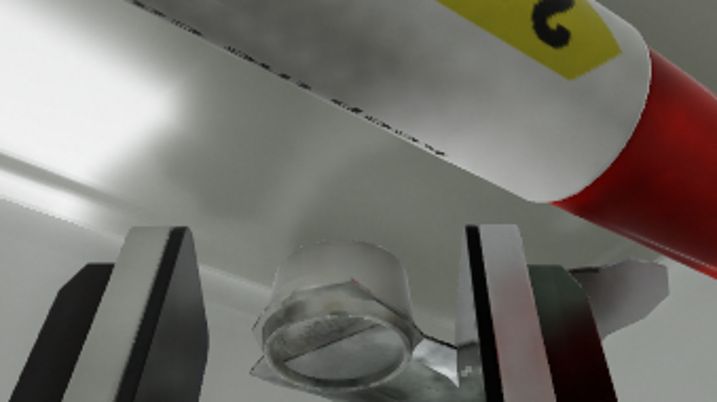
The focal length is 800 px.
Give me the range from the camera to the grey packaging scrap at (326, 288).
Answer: The depth of the grey packaging scrap at (326, 288) is 0.095 m.
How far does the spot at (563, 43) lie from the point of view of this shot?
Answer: As far as I can tell, the spot at (563, 43) is 0.063 m from the camera.
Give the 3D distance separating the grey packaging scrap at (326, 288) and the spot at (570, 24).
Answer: The grey packaging scrap at (326, 288) and the spot at (570, 24) are 0.045 m apart.
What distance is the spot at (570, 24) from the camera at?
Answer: The image puts the spot at (570, 24) at a depth of 0.064 m.
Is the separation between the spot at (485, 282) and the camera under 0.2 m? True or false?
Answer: True.
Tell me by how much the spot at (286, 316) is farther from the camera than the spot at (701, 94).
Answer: In this image, the spot at (286, 316) is behind the spot at (701, 94) by roughly 0.025 m.
